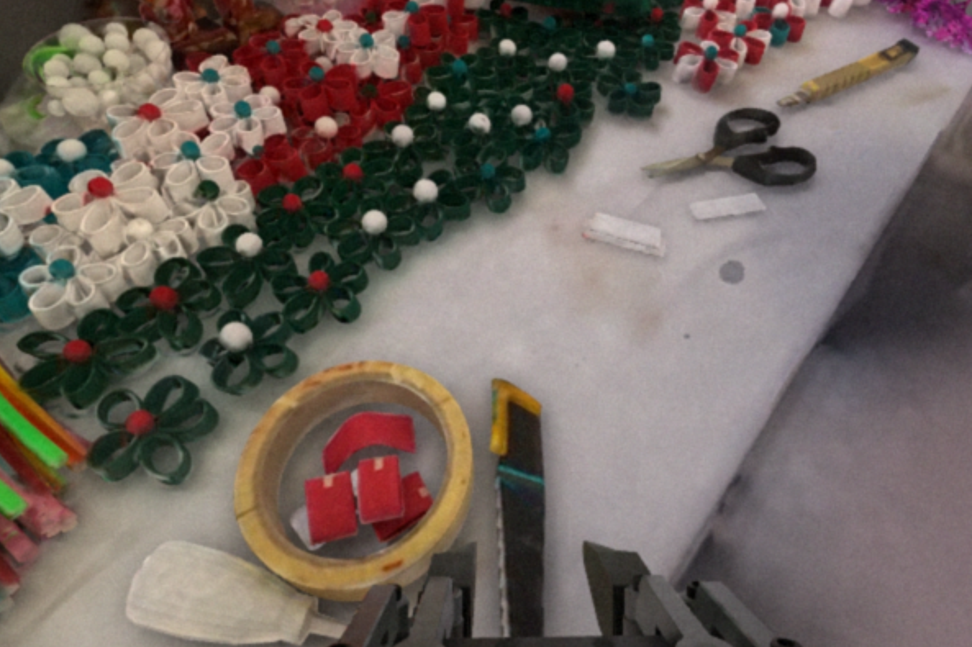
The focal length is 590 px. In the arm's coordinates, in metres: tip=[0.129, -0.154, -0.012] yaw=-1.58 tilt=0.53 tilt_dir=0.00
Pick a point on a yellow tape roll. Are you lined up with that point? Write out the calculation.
Yellow tape roll: at (261, 487)
Going straight down, the gripper lands at: (528, 560)
Offset right in the picture ≈ -0.103 m
Offset up in the picture ≈ 0.024 m
Picture right, in the arm's axes = (cos(yaw), sin(yaw)) = (cos(-1.58), sin(-1.58)) = (-0.009, -1.000)
Picture up, in the arm's axes = (-sin(yaw), cos(yaw)) = (1.000, -0.009)
Move = offset right × picture right + offset up × picture up = -0.103 × (-0.009, -1.000) + 0.024 × (1.000, -0.009) = (0.025, 0.103) m
Goal = tip + move = (0.129, -0.154) + (0.025, 0.103) = (0.154, -0.051) m
Length of the move = √(0.025² + 0.103²) = 0.106 m
Lined up (within 0.02 m)? 0.106 ≥ 0.02, so no
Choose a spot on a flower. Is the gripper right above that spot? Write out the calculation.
Flower: at (254, 344)
Going straight down, the gripper lands at: (528, 560)
Offset right in the picture ≈ -0.125 m
Offset up in the picture ≈ 0.090 m
Picture right, in the arm's axes = (cos(yaw), sin(yaw)) = (cos(-1.58), sin(-1.58)) = (-0.009, -1.000)
Picture up, in the arm's axes = (-sin(yaw), cos(yaw)) = (1.000, -0.009)
Move = offset right × picture right + offset up × picture up = -0.125 × (-0.009, -1.000) + 0.090 × (1.000, -0.009) = (0.091, 0.124) m
Goal = tip + move = (0.129, -0.154) + (0.091, 0.124) = (0.220, -0.030) m
Length of the move = √(0.091² + 0.124²) = 0.154 m
Lined up (within 0.02 m)? 0.154 ≥ 0.02, so no
